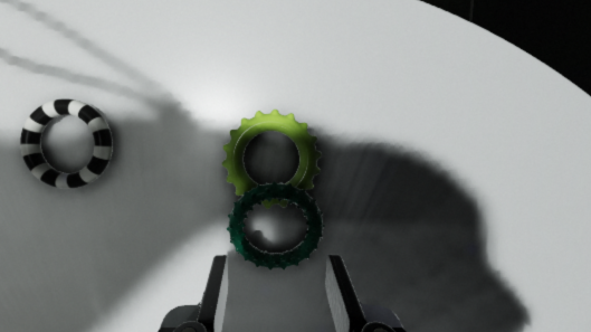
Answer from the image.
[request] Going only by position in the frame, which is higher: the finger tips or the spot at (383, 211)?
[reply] The spot at (383, 211)
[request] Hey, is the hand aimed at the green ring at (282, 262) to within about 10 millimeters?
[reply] No
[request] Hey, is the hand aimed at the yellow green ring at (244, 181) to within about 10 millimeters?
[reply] No
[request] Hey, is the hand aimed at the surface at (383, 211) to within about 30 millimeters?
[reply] No
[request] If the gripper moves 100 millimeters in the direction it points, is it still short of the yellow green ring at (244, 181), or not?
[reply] No
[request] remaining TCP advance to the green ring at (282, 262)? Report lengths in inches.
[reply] 1.5 inches
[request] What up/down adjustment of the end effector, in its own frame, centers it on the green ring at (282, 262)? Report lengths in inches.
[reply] Down by 1.1 inches
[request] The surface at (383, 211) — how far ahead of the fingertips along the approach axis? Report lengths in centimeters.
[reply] 5.4 centimeters
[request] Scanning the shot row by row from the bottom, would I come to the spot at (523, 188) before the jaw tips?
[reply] No
